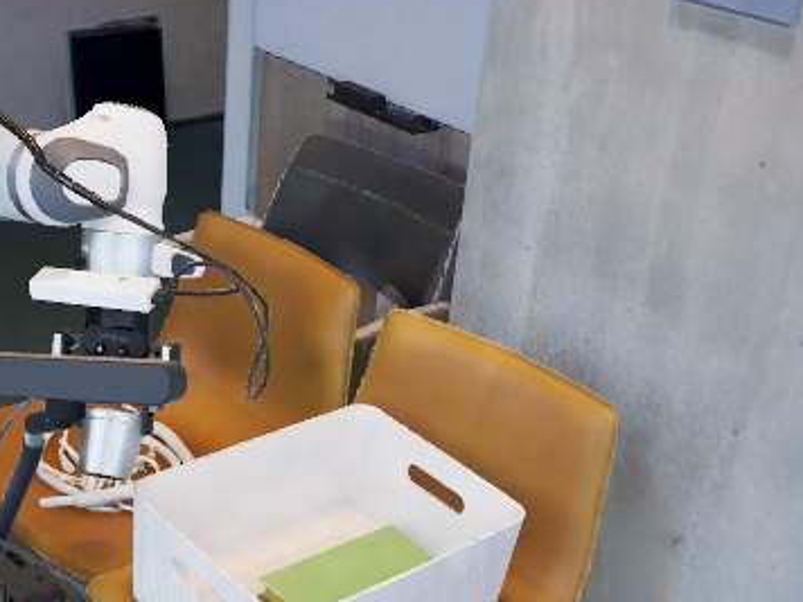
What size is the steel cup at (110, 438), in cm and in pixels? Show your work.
Real size ≈ 7.3 cm
Opposite edges: (104, 477), (115, 410)
Size in the image = √((115 − 104)² + (477 − 410)²) = 68 px
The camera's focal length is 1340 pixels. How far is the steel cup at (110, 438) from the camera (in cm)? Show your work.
Distance from the camera = focal length × real size / size in the image = 1340 × 7.3 / 68 = 143.9 cm
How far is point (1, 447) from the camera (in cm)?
194.3
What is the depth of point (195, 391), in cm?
208.0
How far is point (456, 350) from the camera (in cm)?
169.4
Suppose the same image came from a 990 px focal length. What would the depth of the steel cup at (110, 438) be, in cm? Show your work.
Distance from the camera = focal length × real size / size in the image = 990 × 7.3 / 68 = 106.3 cm
